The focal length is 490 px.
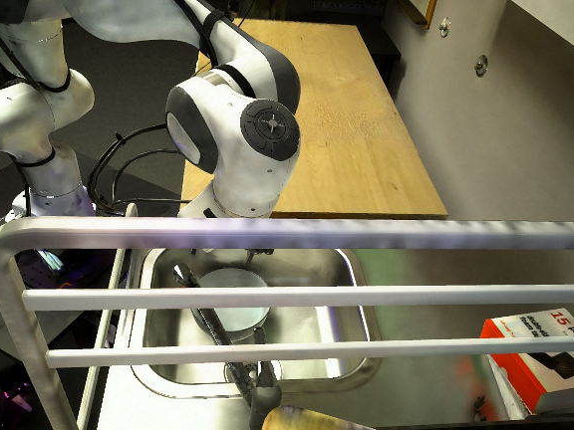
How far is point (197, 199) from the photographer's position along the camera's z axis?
2.065ft

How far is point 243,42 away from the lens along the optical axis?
642 mm

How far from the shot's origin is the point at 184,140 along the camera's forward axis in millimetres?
579

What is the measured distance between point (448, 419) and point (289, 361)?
34.8 cm

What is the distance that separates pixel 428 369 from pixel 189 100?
25.11 inches

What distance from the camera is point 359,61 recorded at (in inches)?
73.30

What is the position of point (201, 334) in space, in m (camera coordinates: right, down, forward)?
(-0.184, 0.260, 1.072)

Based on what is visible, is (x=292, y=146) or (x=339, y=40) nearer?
(x=292, y=146)

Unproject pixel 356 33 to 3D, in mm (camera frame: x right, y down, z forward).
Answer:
(292, -765, 2073)

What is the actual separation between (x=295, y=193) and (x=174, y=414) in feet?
1.998

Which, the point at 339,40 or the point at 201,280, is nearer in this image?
the point at 201,280

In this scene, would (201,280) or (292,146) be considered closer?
(292,146)

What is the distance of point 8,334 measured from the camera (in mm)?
1040

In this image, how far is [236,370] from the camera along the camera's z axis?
2.585 ft

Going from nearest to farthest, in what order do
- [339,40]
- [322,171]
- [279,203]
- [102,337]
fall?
[102,337] < [279,203] < [322,171] < [339,40]

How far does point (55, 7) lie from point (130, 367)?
583 mm

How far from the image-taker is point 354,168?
1.329m

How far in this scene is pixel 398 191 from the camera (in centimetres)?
127.1

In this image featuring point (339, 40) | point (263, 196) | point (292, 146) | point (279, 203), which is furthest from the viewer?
point (339, 40)

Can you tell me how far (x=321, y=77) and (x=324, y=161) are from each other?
0.515 metres

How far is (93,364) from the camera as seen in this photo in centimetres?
53.4

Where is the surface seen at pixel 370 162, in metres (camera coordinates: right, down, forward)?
(0.230, -0.144, 1.358)

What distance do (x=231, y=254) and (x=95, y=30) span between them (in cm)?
58.3
